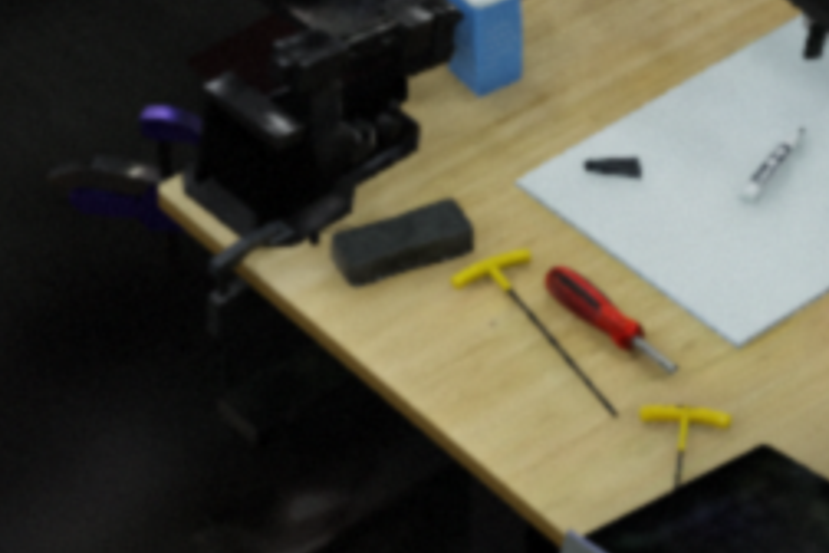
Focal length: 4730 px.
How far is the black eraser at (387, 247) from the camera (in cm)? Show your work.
Real size ≈ 13.0 cm
Endpoints: (335, 263), (470, 222)
Size in pixels = √((470 − 335)² + (263 − 222)²) = 141 px
Depth = focal length × real size ÷ size in pixels = 4730 × 13.0 ÷ 141 = 436.1 cm
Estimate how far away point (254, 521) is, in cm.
514.7
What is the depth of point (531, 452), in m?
4.151
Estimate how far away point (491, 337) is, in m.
4.261
